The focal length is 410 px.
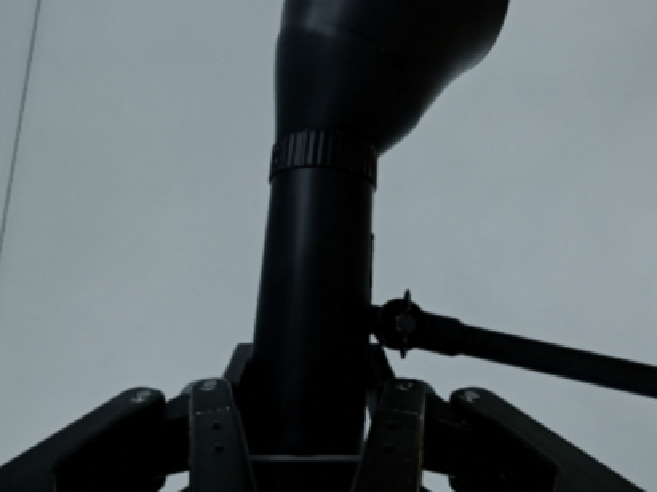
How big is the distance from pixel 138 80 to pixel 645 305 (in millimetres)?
1079

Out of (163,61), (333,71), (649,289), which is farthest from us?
(163,61)

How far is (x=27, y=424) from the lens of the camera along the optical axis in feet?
2.643

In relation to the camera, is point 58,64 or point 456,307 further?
point 58,64

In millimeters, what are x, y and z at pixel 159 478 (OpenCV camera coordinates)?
(-49, 64, 119)

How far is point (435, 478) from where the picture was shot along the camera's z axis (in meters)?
0.771

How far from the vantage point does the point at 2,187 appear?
32.69 inches

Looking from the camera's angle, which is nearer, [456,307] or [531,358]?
[531,358]

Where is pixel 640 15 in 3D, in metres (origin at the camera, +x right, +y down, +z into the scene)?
(0.608, -0.460, 0.791)

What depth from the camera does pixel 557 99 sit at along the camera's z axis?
0.790 metres

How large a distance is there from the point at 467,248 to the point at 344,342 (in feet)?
2.269

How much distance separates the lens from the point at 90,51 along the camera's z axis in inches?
32.92

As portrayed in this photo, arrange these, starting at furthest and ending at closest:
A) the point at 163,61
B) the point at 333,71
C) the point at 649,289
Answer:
1. the point at 163,61
2. the point at 649,289
3. the point at 333,71

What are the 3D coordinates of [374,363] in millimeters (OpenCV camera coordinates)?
(15, 40, 150)

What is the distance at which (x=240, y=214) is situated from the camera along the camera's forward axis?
0.806 metres

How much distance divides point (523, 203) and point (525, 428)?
0.761m

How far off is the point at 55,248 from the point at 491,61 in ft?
3.169

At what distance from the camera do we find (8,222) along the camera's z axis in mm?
826

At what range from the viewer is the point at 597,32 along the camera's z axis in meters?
0.793

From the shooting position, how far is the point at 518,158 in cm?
78.9

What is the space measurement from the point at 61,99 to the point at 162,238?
1.278 ft

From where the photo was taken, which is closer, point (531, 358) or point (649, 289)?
point (531, 358)

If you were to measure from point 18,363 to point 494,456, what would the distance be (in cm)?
97.6
